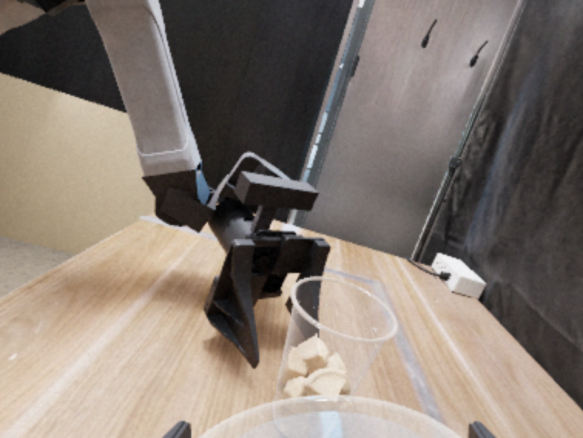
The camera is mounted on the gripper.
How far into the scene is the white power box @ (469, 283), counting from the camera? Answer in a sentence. Its depth is about 71.0 cm.
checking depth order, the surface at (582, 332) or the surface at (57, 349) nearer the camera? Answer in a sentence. It's the surface at (57, 349).
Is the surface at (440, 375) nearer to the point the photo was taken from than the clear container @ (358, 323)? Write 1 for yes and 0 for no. 0
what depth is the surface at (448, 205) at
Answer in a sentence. The camera is 93.9 cm from the surface at (448, 205).
